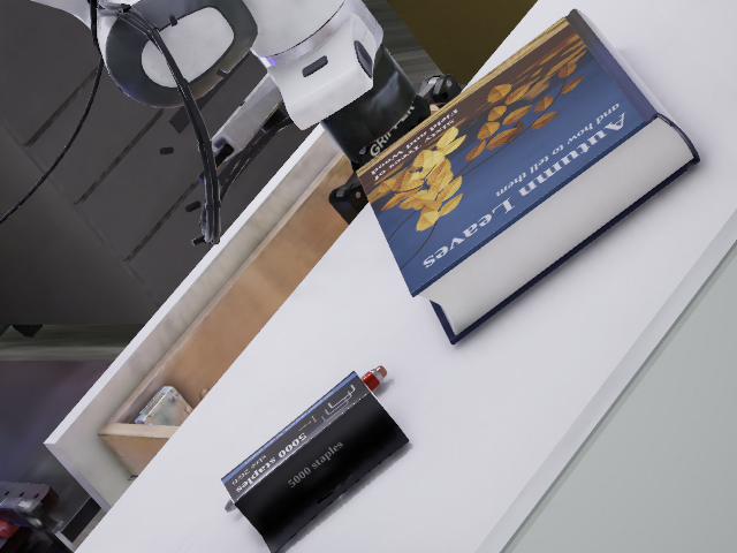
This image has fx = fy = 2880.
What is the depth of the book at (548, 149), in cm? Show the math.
Physical size ≈ 19.5 cm
Edge pixels: (397, 263), (642, 80)
Size in the image = √((642 - 397)² + (263 - 80)²) = 306 px
Depth = focal length · physical size / size in the image = 2880 · 19.5 / 306 = 183.5 cm
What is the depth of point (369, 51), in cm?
210.9
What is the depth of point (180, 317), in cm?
230.4
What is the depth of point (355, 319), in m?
1.933
